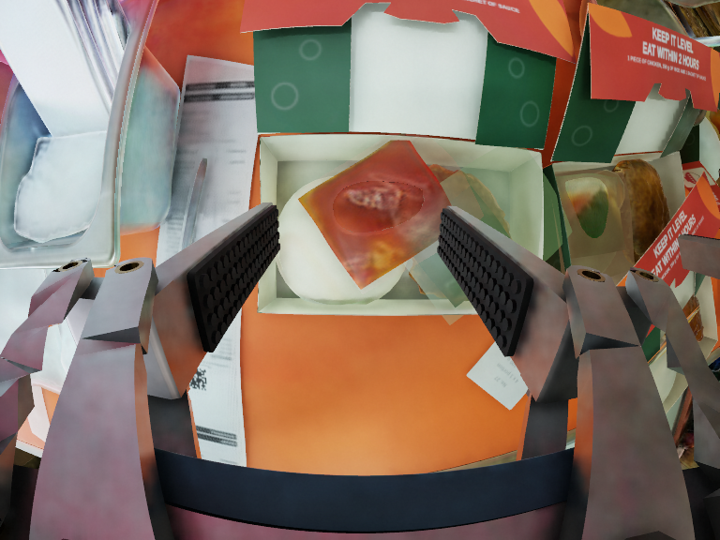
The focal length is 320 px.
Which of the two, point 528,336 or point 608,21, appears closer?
point 528,336

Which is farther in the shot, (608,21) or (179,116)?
(179,116)

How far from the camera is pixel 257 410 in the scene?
238 mm

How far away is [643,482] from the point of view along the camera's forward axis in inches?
0.50

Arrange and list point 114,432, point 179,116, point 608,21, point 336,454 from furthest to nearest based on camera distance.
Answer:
point 336,454
point 179,116
point 608,21
point 114,432

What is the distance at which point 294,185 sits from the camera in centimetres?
21.9

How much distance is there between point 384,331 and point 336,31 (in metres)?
0.20

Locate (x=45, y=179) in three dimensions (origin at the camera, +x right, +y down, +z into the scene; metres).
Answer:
(-0.221, -0.064, 0.140)

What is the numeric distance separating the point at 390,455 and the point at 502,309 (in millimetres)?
231

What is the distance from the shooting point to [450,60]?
147 mm

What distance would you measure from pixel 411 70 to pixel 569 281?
0.501 ft

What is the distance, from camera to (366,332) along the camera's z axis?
0.23 meters

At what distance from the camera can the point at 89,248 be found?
4.97 inches

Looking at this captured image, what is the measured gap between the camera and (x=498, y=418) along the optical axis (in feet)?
0.80

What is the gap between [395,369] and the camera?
0.24 metres

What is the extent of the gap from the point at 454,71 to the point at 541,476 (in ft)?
0.61

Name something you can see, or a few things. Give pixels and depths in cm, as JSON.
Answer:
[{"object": "red sauce sachet", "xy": [391, 232], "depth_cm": 18.0}]

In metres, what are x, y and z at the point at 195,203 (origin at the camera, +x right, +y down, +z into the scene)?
(-0.122, -0.049, 0.213)
